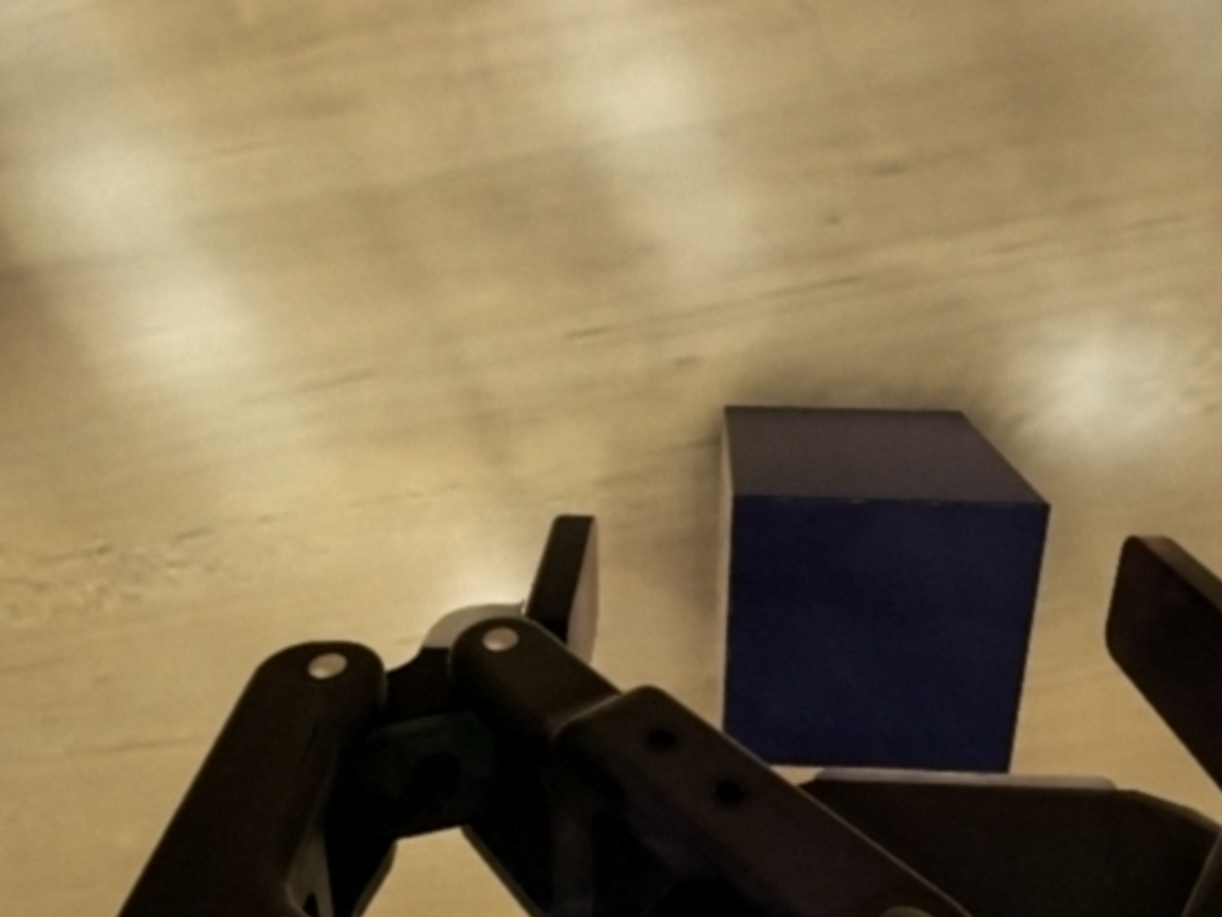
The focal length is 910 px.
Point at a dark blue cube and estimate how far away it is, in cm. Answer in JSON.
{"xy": [878, 529], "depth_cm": 14.2}
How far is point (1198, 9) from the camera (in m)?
0.16
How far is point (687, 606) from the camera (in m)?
0.20
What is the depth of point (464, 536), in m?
0.20
